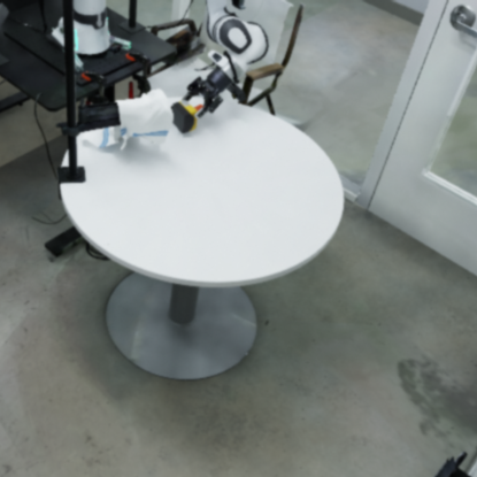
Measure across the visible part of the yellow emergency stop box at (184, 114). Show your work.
Real span ≈ 9.4 cm
Edge pixels: (179, 130), (188, 102)
Apparent span = √((188 − 179)² + (130 − 102)²) = 29 px
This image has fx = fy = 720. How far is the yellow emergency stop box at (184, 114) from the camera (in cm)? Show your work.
Distance = focal length × real span / apparent span = 720 × 9.4 / 29 = 233.4 cm
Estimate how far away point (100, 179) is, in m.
2.246
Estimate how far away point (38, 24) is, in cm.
269.9
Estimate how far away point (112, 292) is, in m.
2.868
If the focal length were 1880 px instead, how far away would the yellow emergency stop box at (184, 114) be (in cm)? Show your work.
Distance = focal length × real span / apparent span = 1880 × 9.4 / 29 = 609.4 cm
